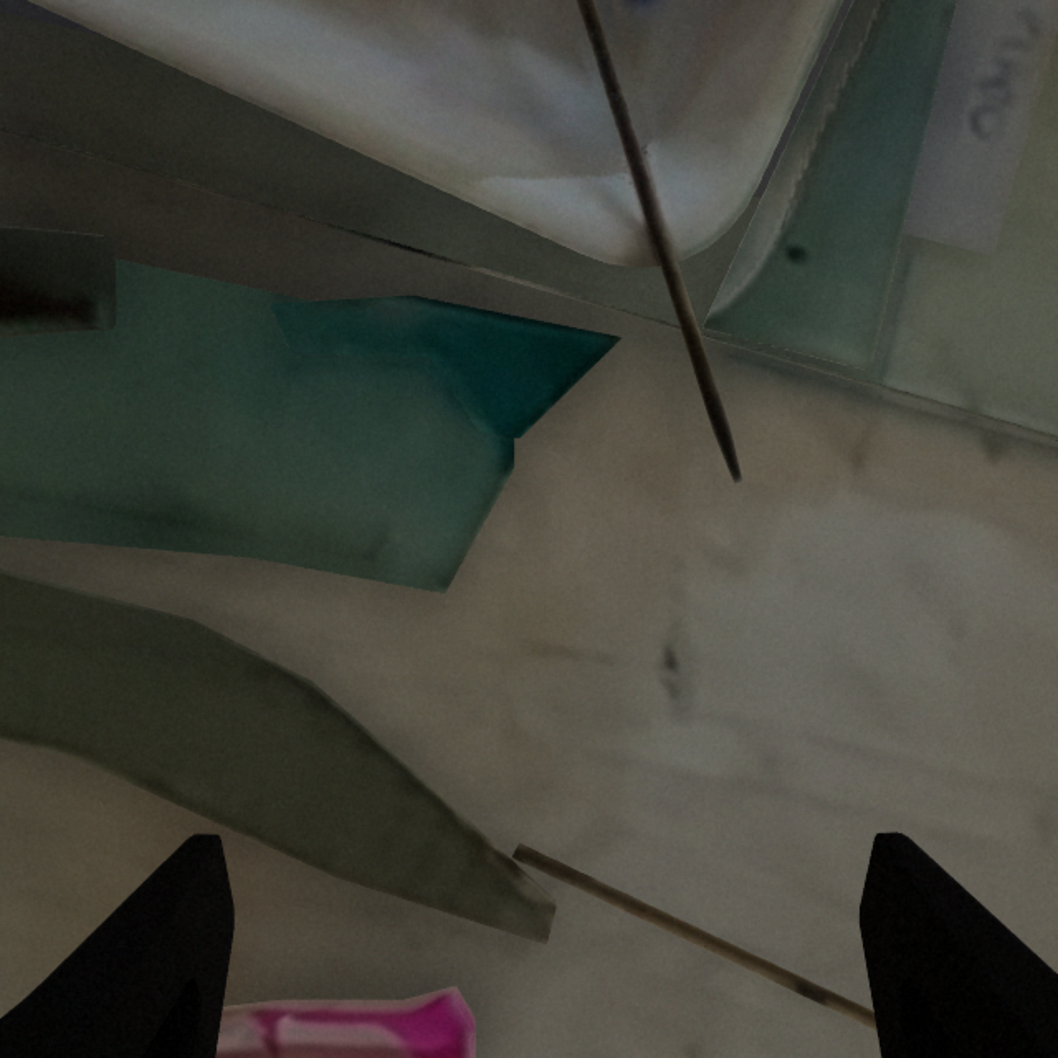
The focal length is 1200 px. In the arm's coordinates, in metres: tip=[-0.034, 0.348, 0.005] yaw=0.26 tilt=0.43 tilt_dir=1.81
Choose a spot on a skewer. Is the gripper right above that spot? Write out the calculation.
Skewer: at (615, 100)
Going straight down, the gripper lands at: (534, 662)
Offset right in the image ≈ 0.012 m
Offset up in the image ≈ 0.100 m
Image right, in the arm's axes = (cos(yaw), sin(yaw)) = (cos(0.26), sin(0.26)) = (0.966, 0.257)
Image up, in the arm's axes = (-sin(yaw), cos(yaw)) = (-0.257, 0.966)
Move = offset right × image right + offset up × image up = 0.012 × (0.966, 0.257) + 0.100 × (-0.257, 0.966) = (-0.014, 0.100) m
New position = tip + move = (-0.034, 0.348) + (-0.014, 0.100) = (-0.048, 0.448) m
Length of the move = √((-0.014)² + 0.100²) = 0.101 m
Lined up (within 0.02 m)? 0.101 ≥ 0.02, so no
